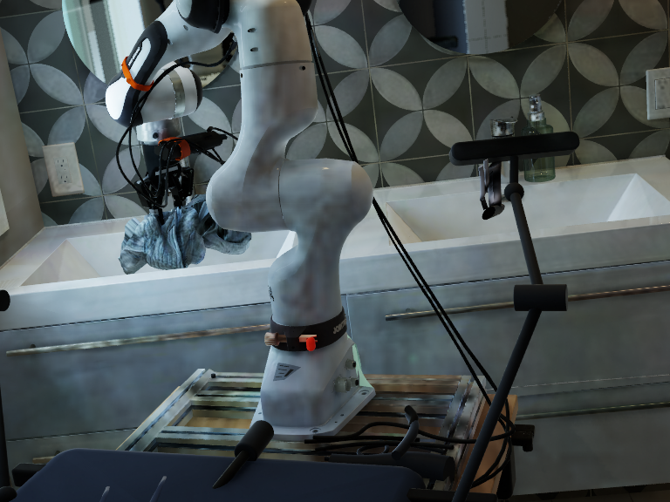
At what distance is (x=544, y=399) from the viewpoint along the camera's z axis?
192.4 centimetres

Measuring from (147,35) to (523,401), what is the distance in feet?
3.275

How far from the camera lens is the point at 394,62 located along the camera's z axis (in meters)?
2.222

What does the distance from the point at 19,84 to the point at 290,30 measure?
1.095m

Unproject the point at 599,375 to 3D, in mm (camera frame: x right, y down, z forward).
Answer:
(511, 240, 1899)

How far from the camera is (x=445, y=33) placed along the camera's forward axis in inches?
86.16

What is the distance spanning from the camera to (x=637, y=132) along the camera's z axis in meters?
2.257

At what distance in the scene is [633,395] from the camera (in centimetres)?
191.6

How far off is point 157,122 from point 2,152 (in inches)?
18.77

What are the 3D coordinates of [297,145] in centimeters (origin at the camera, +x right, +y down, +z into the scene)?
(-9.0, -24.8, 228.6)

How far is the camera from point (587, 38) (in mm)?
2196

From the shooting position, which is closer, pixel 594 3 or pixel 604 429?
pixel 604 429

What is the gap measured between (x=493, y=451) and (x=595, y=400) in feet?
1.926

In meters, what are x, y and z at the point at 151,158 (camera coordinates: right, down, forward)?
(-0.366, -0.185, 1.923)

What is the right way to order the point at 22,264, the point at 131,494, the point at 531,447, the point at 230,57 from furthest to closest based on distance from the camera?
the point at 230,57 > the point at 22,264 > the point at 531,447 > the point at 131,494

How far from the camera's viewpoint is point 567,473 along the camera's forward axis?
1974mm

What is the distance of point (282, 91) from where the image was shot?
1402mm

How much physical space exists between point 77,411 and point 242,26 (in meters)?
0.933

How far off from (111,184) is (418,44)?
0.799 metres

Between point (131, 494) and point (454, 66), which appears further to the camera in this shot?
point (454, 66)

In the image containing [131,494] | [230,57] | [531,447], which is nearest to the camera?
[131,494]

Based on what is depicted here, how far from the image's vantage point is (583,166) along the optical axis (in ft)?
7.459

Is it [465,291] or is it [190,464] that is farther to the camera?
[465,291]
